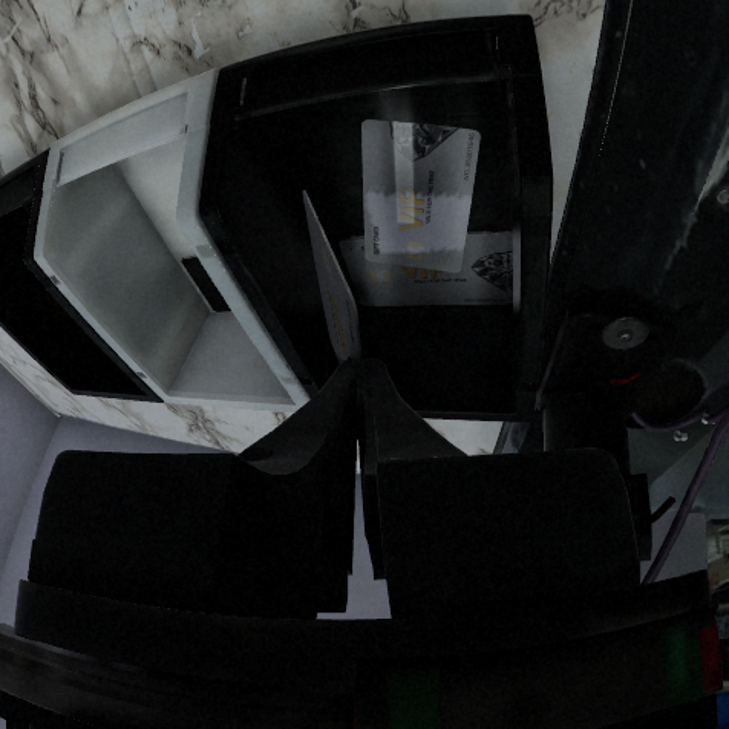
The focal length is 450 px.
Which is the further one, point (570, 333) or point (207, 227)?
point (570, 333)

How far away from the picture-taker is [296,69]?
0.461 feet

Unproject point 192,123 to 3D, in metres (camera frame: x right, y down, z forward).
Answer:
(-0.070, -0.095, 0.152)

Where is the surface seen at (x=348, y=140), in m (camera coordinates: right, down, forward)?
(-0.009, -0.106, 0.195)

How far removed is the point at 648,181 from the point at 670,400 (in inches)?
8.97

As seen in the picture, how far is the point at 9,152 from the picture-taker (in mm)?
227

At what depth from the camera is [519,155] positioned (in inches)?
4.52

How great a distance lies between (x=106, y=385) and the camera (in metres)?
0.316

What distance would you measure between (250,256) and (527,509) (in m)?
0.159

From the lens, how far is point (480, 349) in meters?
0.245

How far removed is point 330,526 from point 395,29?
15.3cm

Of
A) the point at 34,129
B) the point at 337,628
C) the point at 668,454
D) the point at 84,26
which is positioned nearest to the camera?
the point at 337,628

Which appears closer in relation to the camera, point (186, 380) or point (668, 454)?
point (186, 380)

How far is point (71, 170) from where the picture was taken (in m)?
0.183

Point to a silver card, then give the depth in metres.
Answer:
(353,308), 0.112 metres

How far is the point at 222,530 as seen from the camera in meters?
0.032

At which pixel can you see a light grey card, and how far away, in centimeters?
[417, 225], 22.4 centimeters

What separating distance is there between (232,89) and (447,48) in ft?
0.269

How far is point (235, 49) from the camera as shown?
16.6cm
